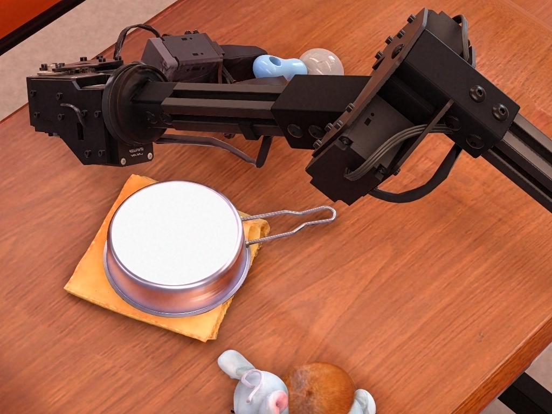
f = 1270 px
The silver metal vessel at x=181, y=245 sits 0.82 meters from the camera.
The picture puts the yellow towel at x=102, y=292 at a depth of 0.83 meters.
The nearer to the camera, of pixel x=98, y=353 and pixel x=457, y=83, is pixel x=457, y=83.
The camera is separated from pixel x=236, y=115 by 0.69 meters.
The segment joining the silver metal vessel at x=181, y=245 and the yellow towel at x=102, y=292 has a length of 0.06 meters.
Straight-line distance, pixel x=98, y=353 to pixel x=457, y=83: 0.33 meters.
